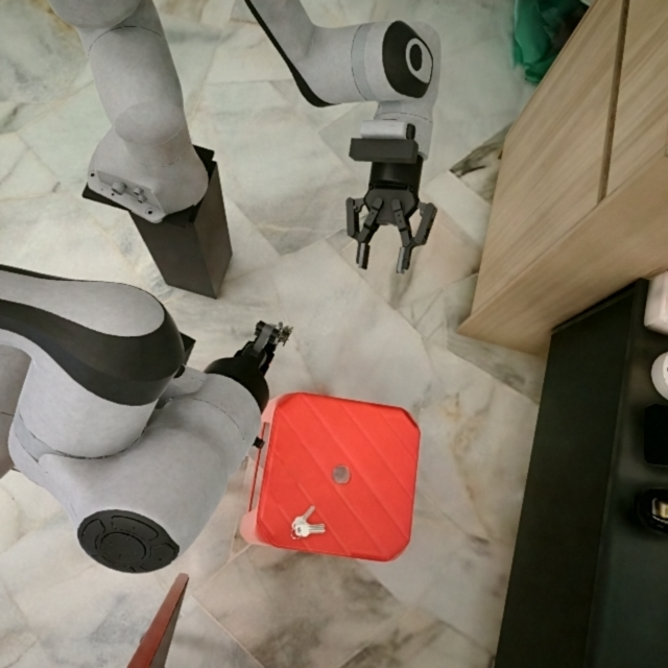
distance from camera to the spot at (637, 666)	89.6 cm
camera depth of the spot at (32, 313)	38.3 cm
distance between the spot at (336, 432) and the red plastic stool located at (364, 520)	16.3 cm
